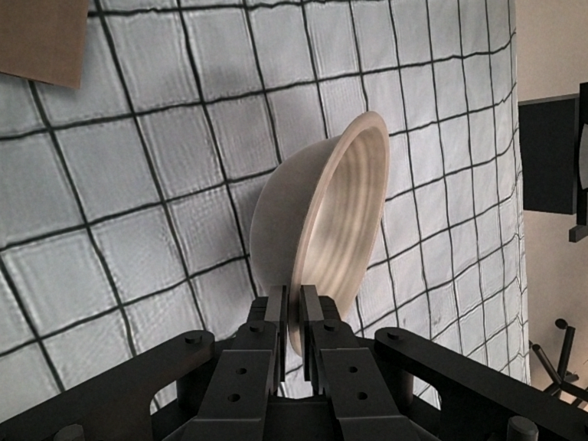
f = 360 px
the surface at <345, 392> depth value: 7.3 cm
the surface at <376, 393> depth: 7.3 cm
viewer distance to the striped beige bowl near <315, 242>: 25.0 cm
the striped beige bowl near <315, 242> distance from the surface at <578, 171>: 38.9 cm
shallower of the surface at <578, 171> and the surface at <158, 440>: the surface at <158, 440>
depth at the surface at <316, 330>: 11.0 cm
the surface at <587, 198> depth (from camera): 44.0 cm
